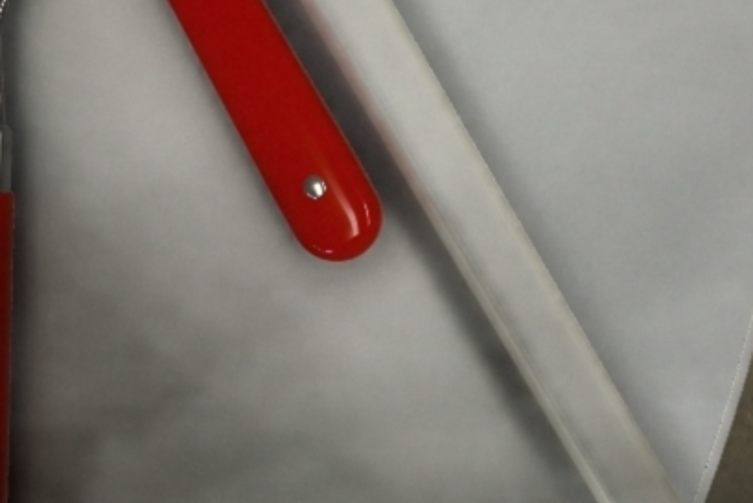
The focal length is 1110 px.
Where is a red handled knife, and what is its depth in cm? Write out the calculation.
Position in the image: (308, 152)
Endpoints: (232, 123), (311, 79)
Span in the image = √((311 - 232)² + (123 - 79)²) = 90 px
Physical span ≈ 1.8 cm
Depth = focal length × physical span / span in the image = 1110 × 1.8 / 90 = 22.2 cm
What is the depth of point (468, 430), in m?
0.25
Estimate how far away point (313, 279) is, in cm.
23.8
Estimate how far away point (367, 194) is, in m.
0.23
